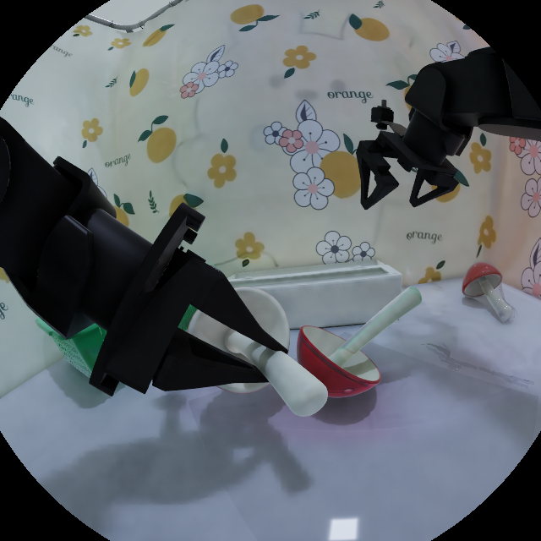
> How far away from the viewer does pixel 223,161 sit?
~42.1 cm
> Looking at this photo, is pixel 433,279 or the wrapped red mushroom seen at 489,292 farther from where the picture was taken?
Pixel 433,279
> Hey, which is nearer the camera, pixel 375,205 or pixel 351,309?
Pixel 351,309
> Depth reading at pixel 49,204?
~6.4 cm
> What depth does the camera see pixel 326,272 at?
~39.3 cm
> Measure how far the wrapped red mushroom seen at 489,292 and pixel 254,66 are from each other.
~64.0 cm
